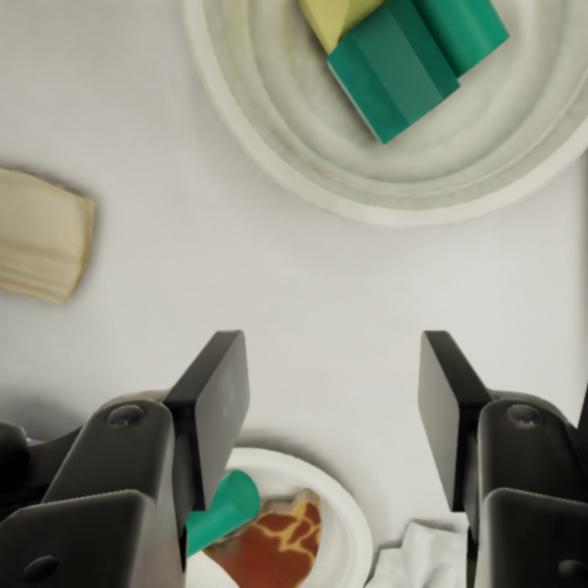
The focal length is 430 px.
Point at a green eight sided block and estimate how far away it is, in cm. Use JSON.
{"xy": [390, 102], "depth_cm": 16.2}
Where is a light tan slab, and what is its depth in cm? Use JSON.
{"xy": [44, 220], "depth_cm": 21.0}
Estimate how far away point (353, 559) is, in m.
0.26
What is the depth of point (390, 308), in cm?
23.1
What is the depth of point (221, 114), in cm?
14.6
